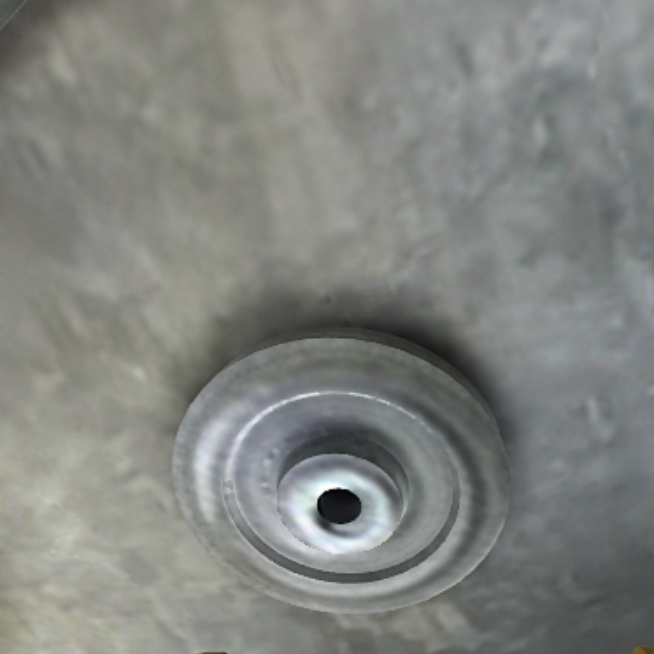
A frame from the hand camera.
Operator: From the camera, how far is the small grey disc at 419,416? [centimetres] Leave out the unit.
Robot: 11.3
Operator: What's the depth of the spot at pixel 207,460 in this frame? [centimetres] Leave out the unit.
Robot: 13.3
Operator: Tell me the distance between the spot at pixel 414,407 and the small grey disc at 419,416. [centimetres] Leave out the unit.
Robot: 0.3
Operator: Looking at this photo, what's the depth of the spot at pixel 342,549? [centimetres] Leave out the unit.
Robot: 12.9
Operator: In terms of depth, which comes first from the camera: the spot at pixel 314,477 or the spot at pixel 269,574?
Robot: spot at pixel 314,477
